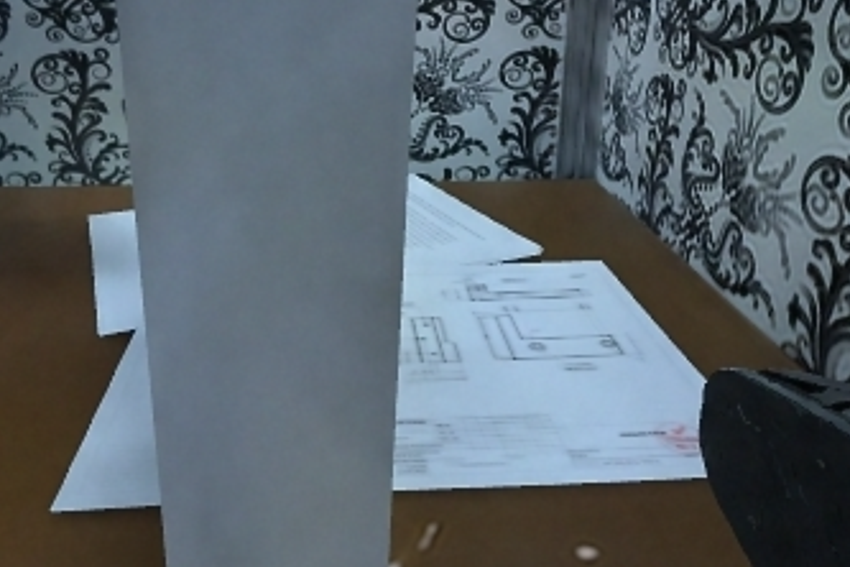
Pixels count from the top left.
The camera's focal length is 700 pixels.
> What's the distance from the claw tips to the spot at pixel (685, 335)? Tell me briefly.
37 cm in a straight line.
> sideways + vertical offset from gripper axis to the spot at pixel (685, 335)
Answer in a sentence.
Move the gripper 19 cm right and 15 cm down.
